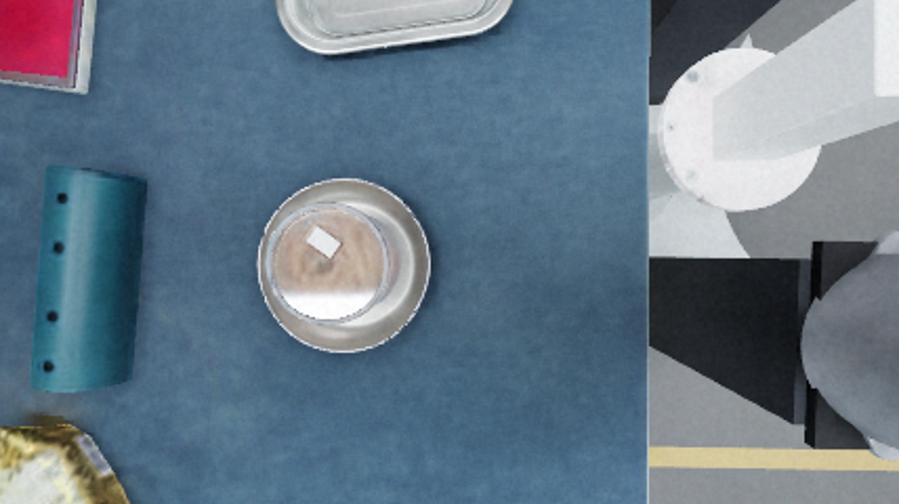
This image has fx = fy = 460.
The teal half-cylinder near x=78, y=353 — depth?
About 33.9 cm from the camera.

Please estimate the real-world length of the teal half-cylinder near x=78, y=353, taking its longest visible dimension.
Estimated 16.4 cm.

